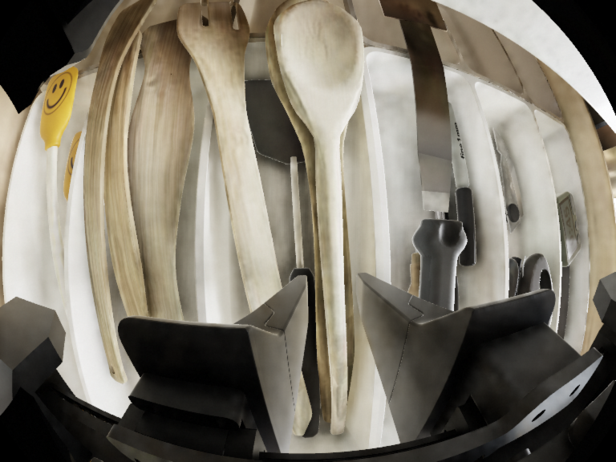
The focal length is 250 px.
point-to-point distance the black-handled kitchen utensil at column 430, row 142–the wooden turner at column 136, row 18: 229 mm.
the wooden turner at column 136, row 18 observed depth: 100 mm.
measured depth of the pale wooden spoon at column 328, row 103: 112 mm.
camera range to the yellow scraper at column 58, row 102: 101 mm.
